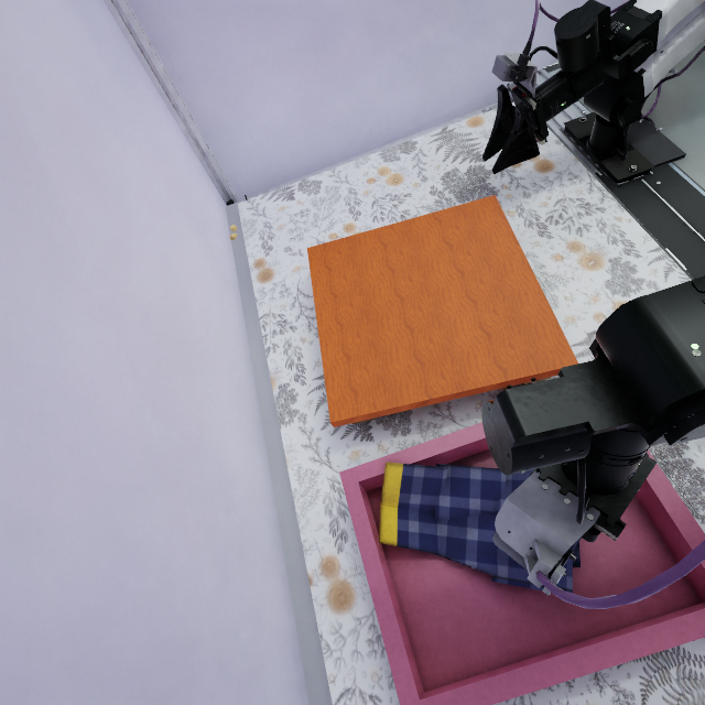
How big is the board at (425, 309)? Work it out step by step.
Real span ≈ 35.6 cm
Endpoints: (318, 334), (538, 283)
Span in the image = √((538 − 318)² + (334 − 283)²) = 226 px
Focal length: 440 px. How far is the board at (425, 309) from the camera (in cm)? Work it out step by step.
Distance from the camera = focal length × real span / span in the image = 440 × 35.6 / 226 = 69.3 cm
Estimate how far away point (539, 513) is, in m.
0.364
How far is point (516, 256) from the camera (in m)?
0.723
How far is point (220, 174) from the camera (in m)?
1.039
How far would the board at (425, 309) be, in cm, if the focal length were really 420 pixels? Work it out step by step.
Distance from the camera = focal length × real span / span in the image = 420 × 35.6 / 226 = 66.2 cm
